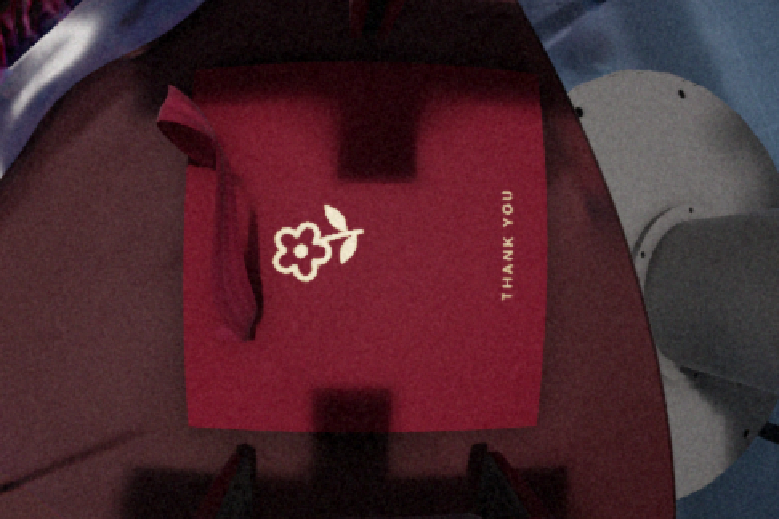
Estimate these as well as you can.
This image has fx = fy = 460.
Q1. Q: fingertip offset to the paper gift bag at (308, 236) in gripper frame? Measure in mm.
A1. Roughly 20 mm to the left, 86 mm up and 16 mm forward.

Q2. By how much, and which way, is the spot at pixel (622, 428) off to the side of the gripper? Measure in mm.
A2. 111 mm to the right, more or less.

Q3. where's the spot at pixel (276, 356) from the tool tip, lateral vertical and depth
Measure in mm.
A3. Roughly 32 mm to the left, 44 mm up and 13 mm forward.

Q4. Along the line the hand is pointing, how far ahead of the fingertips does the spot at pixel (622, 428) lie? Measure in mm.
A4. Still 15 mm.

